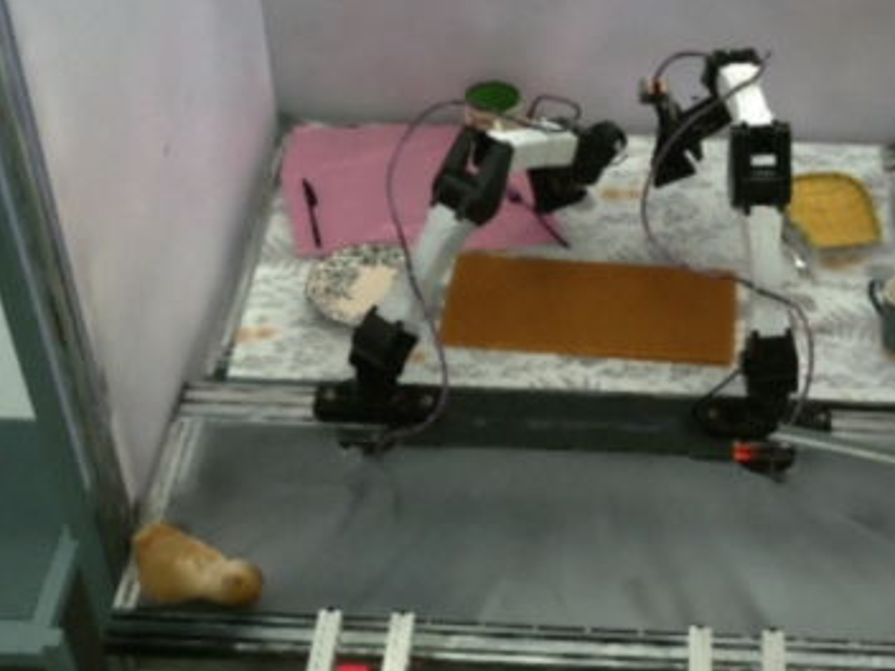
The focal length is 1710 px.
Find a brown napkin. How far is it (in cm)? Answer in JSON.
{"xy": [553, 301], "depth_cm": 287.6}
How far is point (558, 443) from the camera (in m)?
2.641
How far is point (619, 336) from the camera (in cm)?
281.6
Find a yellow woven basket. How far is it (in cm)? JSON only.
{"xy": [850, 217], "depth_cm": 306.1}
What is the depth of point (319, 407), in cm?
266.0
